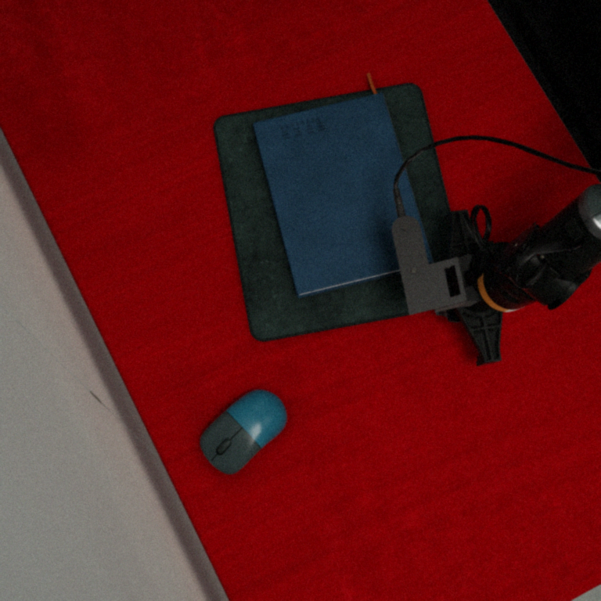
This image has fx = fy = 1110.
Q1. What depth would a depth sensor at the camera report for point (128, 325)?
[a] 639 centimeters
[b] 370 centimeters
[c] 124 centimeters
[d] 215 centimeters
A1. c

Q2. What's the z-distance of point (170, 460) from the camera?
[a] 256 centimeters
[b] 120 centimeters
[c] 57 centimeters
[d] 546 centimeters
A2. b

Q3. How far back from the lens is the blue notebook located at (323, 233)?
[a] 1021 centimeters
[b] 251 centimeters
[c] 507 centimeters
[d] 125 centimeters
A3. d

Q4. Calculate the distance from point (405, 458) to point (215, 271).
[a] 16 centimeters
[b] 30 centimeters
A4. b

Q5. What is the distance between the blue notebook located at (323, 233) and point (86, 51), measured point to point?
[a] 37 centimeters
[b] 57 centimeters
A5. a

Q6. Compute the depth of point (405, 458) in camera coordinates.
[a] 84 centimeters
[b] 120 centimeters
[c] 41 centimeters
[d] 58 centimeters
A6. b

